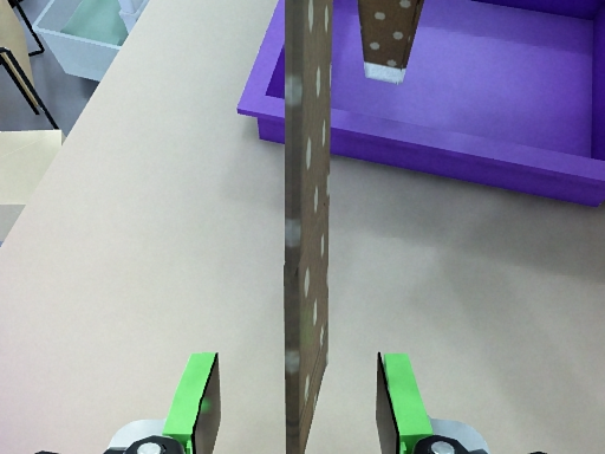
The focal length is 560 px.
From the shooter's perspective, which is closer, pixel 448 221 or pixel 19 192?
pixel 448 221

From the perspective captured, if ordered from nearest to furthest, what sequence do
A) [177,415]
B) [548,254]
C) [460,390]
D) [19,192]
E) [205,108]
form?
[177,415] < [460,390] < [548,254] < [205,108] < [19,192]

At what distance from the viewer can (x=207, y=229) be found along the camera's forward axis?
546 mm

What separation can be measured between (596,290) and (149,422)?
1.609ft

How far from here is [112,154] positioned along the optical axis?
0.588m

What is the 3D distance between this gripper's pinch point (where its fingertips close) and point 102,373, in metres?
0.371

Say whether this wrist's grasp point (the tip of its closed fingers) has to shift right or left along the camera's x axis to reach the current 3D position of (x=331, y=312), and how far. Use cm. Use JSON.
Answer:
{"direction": "right", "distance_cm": 2.8}

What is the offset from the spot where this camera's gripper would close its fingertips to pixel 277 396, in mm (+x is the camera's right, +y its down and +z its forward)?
(-20, 98, 309)

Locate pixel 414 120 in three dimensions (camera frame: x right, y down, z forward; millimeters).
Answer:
(120, -115, 601)

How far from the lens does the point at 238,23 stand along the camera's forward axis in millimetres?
676

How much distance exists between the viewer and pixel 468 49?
0.649m

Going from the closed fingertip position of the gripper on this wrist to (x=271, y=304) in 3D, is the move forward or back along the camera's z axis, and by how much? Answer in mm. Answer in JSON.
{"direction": "forward", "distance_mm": 347}

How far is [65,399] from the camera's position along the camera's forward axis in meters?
0.472

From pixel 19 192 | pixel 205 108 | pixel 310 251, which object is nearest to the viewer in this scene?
pixel 310 251

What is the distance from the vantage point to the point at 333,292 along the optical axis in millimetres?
515

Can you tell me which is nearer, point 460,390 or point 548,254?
point 460,390

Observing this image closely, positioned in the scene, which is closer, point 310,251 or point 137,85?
point 310,251

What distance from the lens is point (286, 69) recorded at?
0.133 meters

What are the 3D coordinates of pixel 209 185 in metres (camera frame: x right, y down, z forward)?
(-0.095, -0.043, 0.570)

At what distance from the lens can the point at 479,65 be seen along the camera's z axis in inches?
25.07

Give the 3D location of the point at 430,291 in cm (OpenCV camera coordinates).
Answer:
(11.8, 5.9, 51.5)

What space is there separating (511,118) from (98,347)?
0.474 meters

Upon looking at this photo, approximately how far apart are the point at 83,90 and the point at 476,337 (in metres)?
1.608

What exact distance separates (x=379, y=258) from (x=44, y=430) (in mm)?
326

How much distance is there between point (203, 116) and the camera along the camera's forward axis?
0.611 meters

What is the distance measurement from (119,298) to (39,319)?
73mm

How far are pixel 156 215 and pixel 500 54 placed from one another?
16.82 inches
